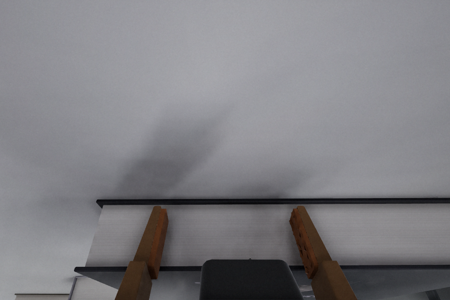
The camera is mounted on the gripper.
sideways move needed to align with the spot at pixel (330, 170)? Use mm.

right by 55

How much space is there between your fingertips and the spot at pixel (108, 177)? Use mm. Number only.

73

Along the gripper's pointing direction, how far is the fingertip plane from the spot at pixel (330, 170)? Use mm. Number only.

8

